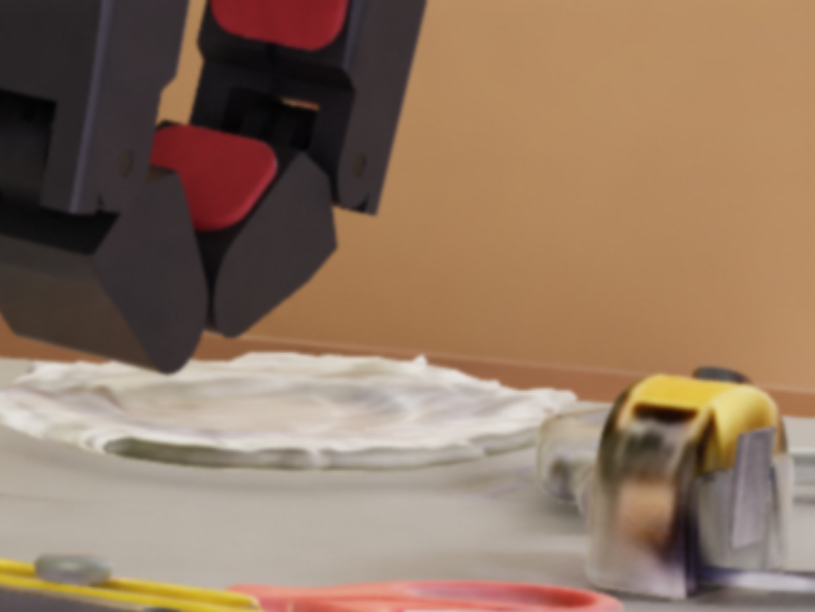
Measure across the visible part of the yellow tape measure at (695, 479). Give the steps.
Actual size ≈ 6.2 cm
Endpoints: (690, 377), (702, 597)
Apparent size = sqrt((702 - 690)^2 + (597 - 377)^2) = 220 px
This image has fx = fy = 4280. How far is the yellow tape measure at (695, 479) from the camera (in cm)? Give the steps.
Depth = focal length * actual size / apparent size = 4280 * 6.2 / 220 = 120.6 cm
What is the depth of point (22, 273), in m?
0.925
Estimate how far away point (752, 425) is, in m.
1.207
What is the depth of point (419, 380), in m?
1.480
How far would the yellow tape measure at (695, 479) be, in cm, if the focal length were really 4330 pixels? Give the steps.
Depth = focal length * actual size / apparent size = 4330 * 6.2 / 220 = 122.0 cm
